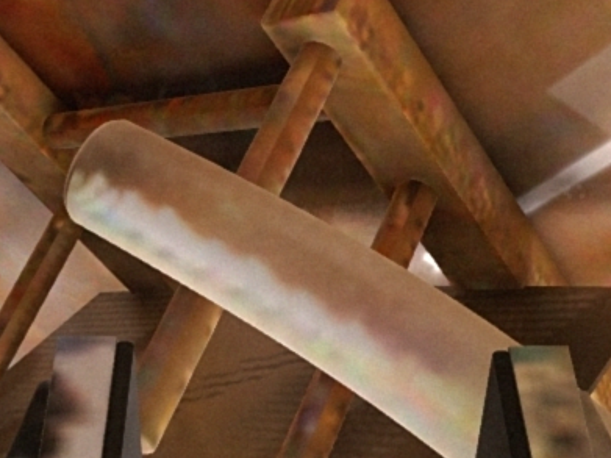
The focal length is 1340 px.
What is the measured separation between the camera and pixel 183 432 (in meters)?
0.305

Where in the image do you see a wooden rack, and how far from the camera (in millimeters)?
(321,33), 264 millimeters

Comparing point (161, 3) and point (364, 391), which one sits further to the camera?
point (161, 3)

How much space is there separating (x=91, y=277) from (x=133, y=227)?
0.834ft

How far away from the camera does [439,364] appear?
0.171 m

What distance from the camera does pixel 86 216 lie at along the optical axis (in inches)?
7.53

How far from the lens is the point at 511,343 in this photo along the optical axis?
17.5 centimetres

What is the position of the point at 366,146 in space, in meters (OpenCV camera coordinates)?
(0.013, -0.018, 0.290)

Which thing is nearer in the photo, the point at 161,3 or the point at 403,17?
the point at 403,17

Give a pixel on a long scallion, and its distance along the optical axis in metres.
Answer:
[235, 247], 0.181 metres

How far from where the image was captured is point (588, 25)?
260 mm

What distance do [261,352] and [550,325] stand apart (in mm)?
74

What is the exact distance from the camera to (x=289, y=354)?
1.060ft

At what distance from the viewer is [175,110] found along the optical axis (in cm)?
31.6

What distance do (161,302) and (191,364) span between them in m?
0.150

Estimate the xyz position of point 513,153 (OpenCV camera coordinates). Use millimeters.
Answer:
(46, -17, 301)

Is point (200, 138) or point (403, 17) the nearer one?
point (403, 17)

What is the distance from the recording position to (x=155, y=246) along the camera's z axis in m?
0.186

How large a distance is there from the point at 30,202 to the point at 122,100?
80 mm
